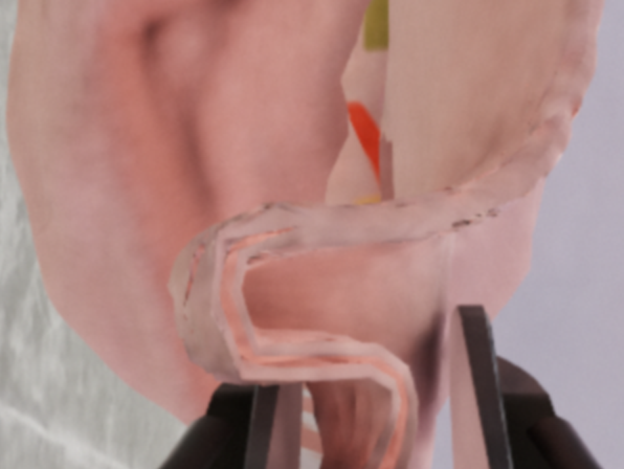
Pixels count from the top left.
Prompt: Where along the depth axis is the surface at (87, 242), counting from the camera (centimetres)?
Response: I'd say 26.6 cm.

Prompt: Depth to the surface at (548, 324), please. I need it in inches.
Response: 22.2 in.

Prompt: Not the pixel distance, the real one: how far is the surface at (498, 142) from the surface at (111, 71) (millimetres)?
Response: Around 141 mm.

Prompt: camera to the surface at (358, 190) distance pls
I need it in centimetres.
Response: I'd say 23.1 cm.

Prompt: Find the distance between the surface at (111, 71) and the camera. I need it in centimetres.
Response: The camera is 25.9 cm from the surface at (111, 71).

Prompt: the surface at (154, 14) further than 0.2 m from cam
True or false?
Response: True.

